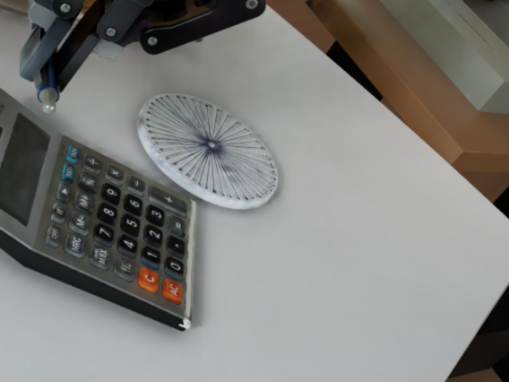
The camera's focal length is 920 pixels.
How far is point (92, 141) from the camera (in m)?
0.56
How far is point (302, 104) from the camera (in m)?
0.74
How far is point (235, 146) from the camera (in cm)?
62.1
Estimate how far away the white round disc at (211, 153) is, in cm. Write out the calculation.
Actual size ≈ 10.1 cm
Edges: (142, 108), (272, 194)
Apparent size = √((272 - 142)² + (194 - 108)²) = 156 px
Distance = focal length · actual size / apparent size = 920 · 10.1 / 156 = 59.6 cm
